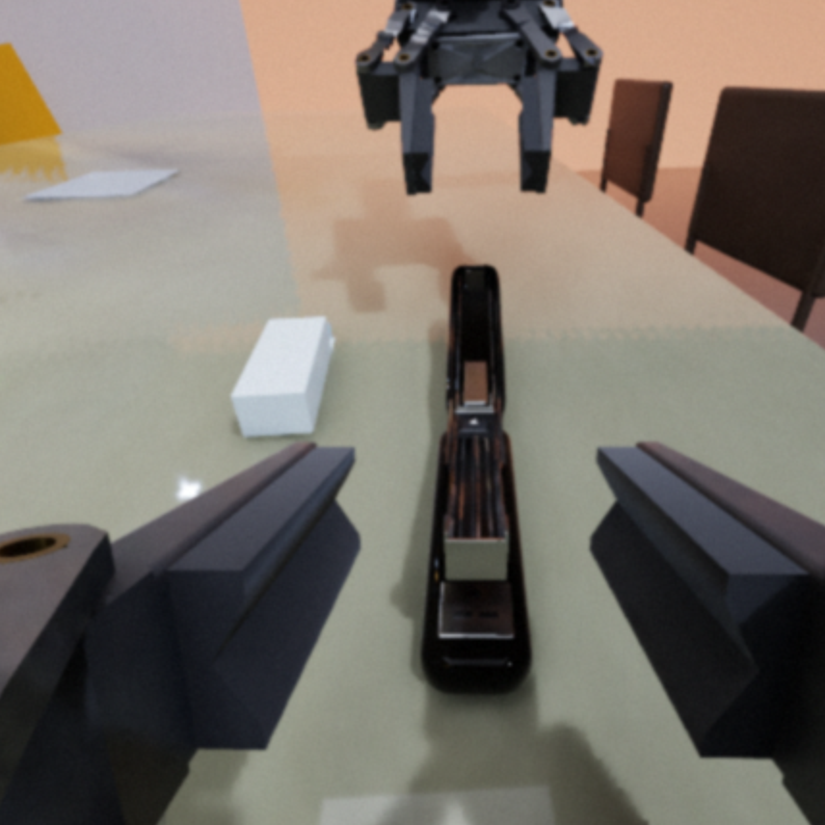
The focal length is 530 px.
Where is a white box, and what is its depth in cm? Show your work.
Location: (299, 351)
Edges: (244, 367), (323, 385)
Span in the image = √((323 - 244)² + (385 - 367)²) = 81 px
Real span ≈ 3.6 cm
Distance = focal length · real span / span in the image = 530 · 3.6 / 81 = 23.6 cm
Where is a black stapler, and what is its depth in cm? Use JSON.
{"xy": [486, 532], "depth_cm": 13.9}
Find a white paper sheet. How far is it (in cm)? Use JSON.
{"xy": [128, 186], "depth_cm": 72.6}
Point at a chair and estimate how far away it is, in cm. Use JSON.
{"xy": [773, 212], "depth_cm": 91.7}
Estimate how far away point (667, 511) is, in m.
0.067
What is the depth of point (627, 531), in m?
0.094
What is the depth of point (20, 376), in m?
0.276
